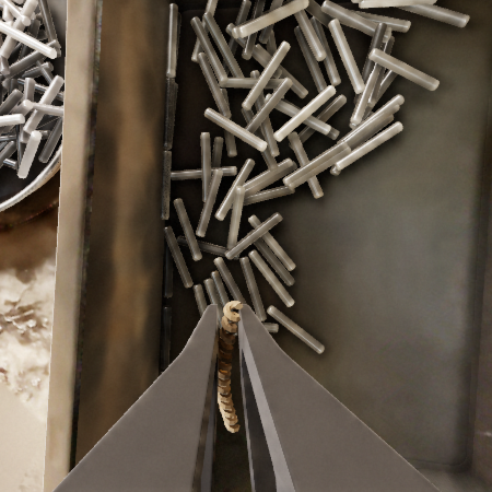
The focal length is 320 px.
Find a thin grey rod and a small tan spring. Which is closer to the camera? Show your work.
Thin grey rod: pixel (167, 252), depth ≈ 26.4 cm
Small tan spring: pixel (225, 367), depth ≈ 10.8 cm
Compare the depths: 10.8 < 26.4
Answer: small tan spring
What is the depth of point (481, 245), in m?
0.237
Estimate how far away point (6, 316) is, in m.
0.303
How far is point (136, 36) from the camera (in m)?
0.192
